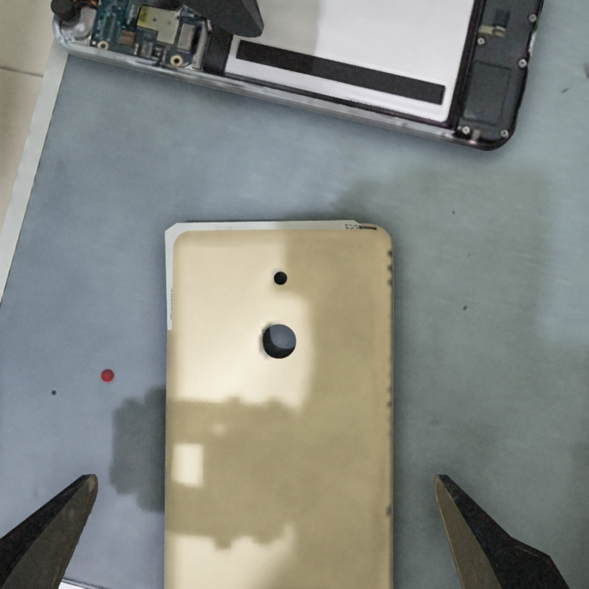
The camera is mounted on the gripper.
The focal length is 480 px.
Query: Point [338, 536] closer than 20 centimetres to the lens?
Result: Yes
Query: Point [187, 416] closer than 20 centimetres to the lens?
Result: Yes
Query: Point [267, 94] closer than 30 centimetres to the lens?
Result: Yes
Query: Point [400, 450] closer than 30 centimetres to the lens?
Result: Yes
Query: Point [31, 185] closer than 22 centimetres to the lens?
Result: Yes
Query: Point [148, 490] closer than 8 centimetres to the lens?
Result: No
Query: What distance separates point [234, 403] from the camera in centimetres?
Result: 14.7 centimetres
